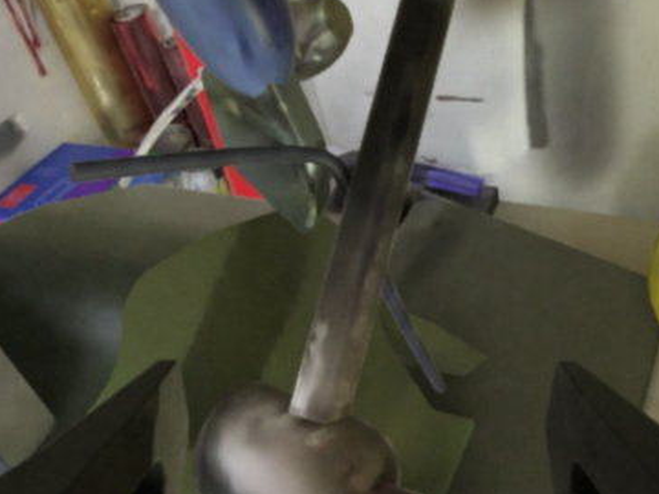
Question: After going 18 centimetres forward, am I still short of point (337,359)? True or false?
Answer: false

